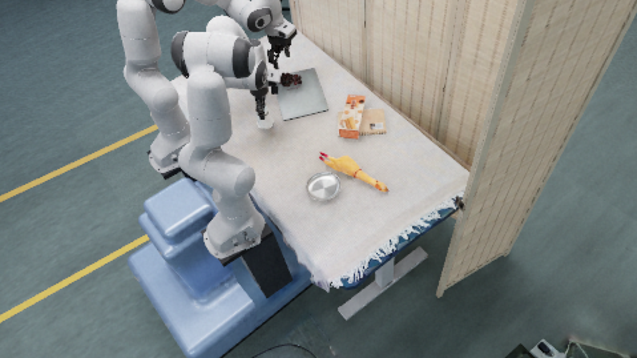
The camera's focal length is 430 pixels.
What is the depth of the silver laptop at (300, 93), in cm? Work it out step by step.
Actual size: about 20.3 cm
Opposite edges: (278, 99), (321, 88)
Size in the image = sqrt((321 - 278)^2 + (99 - 88)^2) = 44 px
Depth = focal length * actual size / size in the image = 430 * 20.3 / 44 = 198.4 cm
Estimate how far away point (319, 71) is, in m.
2.05
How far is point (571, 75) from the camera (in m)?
1.21
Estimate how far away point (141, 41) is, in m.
1.36
